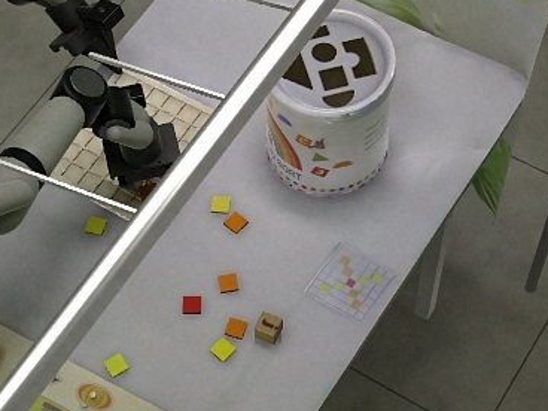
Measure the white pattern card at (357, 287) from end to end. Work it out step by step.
True size ~ 9.1 cm
Edge pixels: (321, 266), (378, 299)
Size in pixels = sqrt((378 - 321)**2 + (299 - 266)**2) = 66 px
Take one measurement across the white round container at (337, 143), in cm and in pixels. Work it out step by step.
True size ~ 17.4 cm
Edge pixels: (266, 147), (388, 141)
Size in pixels = sqrt((388 - 266)**2 + (147 - 141)**2) = 122 px
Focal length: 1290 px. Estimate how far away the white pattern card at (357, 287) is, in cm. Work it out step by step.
Distance from the camera = focal length * true size / size in pixels = 1290 * 9.1 / 66 = 177.9 cm
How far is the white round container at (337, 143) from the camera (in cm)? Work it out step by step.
Distance from the camera = focal length * true size / size in pixels = 1290 * 17.4 / 122 = 184.0 cm
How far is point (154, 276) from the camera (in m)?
1.819
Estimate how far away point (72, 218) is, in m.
1.874
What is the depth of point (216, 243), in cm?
183.9
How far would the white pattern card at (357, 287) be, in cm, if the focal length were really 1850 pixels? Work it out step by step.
Distance from the camera = focal length * true size / size in pixels = 1850 * 9.1 / 66 = 255.1 cm
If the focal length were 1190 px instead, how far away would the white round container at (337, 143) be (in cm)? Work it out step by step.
Distance from the camera = focal length * true size / size in pixels = 1190 * 17.4 / 122 = 169.7 cm
